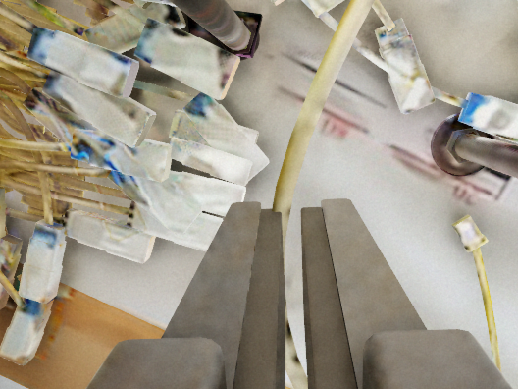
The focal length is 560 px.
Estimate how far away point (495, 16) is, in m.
0.178
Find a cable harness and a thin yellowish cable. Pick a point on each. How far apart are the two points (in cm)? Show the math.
Cable harness: pixel (119, 69), depth ~ 15.8 cm
Thin yellowish cable: pixel (286, 182), depth ~ 7.8 cm
Difference in the image plane ~ 6.1 cm
Depth difference = 15.8 - 7.8 = 8.0 cm
Straight-line distance = sqrt(difference in the image plane**2 + depth difference**2) = sqrt(6.1**2 + 8.0**2) = 10.1 cm
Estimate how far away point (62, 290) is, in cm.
21.0
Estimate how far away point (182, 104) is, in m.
0.190
